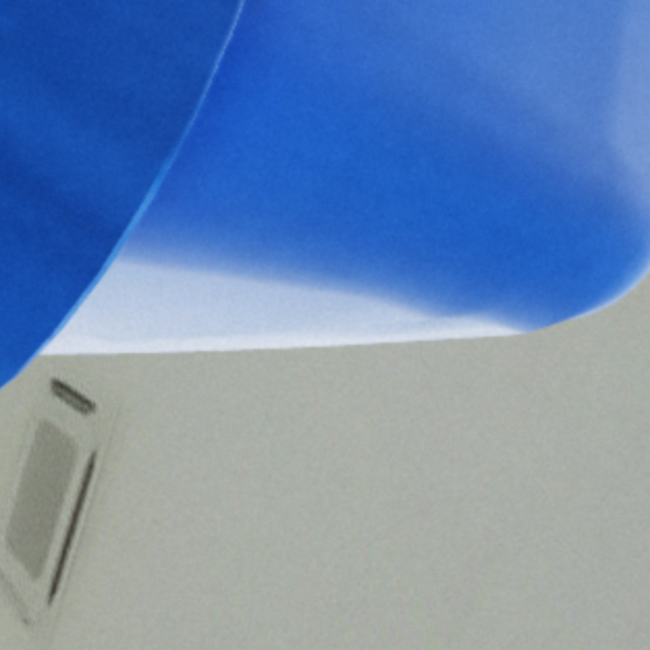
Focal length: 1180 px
The point at (223, 285) has a depth from the camera of 9.1 centimetres.
From the viewpoint of this photo, the point at (495, 217) is 9.0 centimetres away.
In this photo, of the point at (136, 289) and the point at (366, 25), the more distant one is the point at (136, 289).
Weighing the point at (302, 325) against the point at (499, 165) for camera distance, the nearer is the point at (499, 165).
